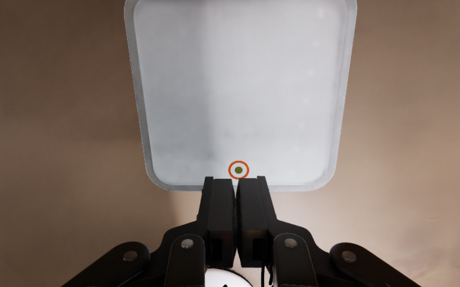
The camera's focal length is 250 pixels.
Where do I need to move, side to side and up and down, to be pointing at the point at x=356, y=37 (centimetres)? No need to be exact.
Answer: 13 right, then 9 up
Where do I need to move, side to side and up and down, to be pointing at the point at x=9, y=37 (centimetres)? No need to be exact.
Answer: 25 left, then 9 up
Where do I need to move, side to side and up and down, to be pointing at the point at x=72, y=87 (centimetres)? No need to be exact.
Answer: 19 left, then 4 up
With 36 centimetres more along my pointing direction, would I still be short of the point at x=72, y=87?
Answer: nope
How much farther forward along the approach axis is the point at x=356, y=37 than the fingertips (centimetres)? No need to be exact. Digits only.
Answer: 16
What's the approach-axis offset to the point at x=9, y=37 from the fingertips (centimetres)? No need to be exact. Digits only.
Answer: 17
